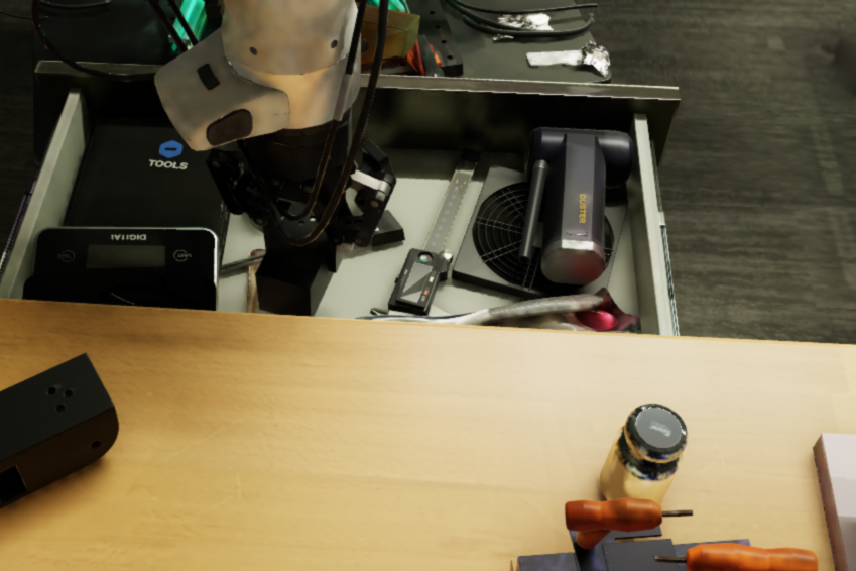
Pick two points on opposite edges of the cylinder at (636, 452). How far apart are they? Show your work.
Actual span ≈ 3.6 cm
Endpoints: (613, 443), (677, 470)
Span in pixels = √((677 − 613)² + (470 − 443)²) = 69 px
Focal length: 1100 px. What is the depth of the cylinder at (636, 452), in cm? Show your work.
Depth = focal length × actual span / span in pixels = 1100 × 3.6 / 69 = 57.4 cm
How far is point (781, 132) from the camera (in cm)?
214.6
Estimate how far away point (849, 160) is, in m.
2.094
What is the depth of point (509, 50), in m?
1.166
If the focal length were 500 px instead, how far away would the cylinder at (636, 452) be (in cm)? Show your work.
Depth = focal length × actual span / span in pixels = 500 × 3.6 / 69 = 26.1 cm
